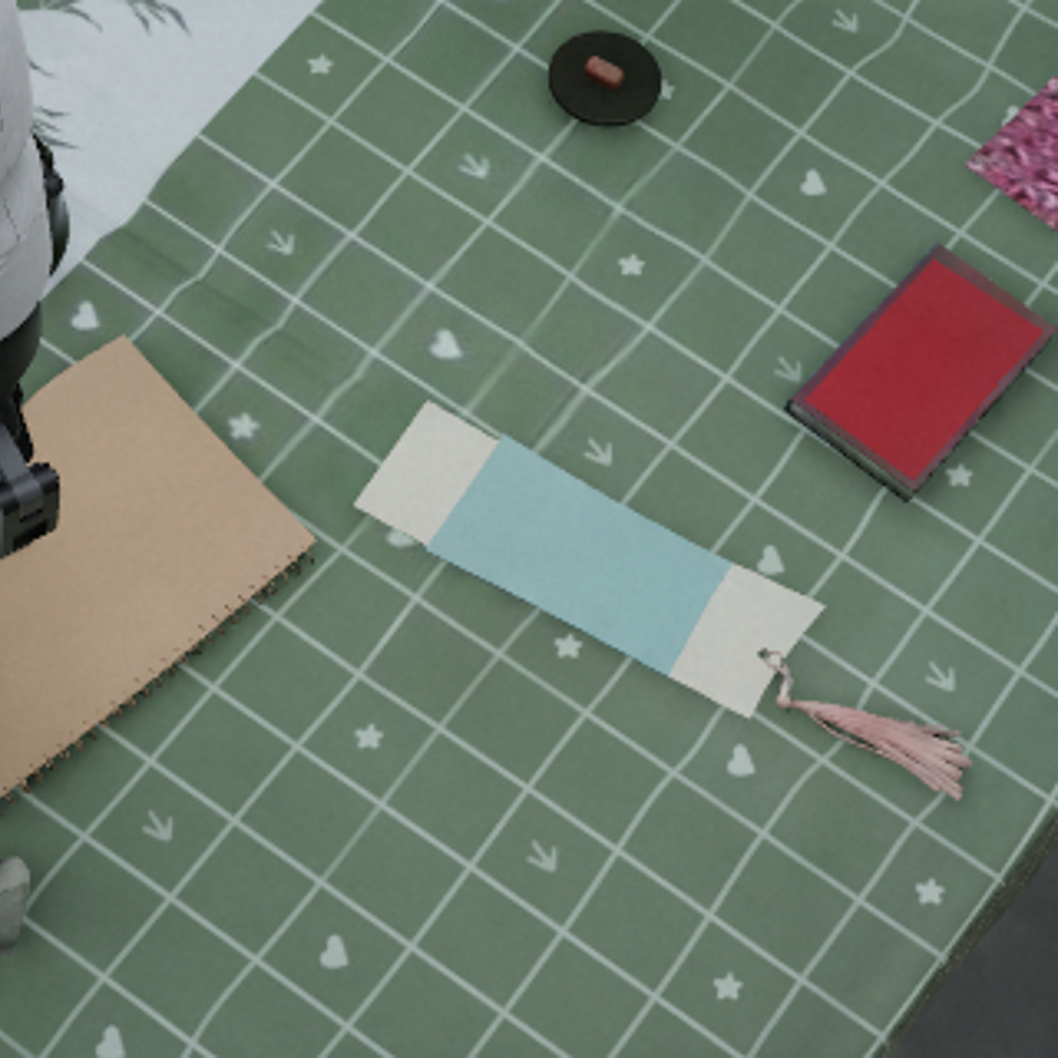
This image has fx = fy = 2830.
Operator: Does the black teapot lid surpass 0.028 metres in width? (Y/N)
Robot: Y
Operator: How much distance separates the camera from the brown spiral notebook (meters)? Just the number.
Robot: 1.31
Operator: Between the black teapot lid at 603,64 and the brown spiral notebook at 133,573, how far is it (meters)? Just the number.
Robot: 0.37
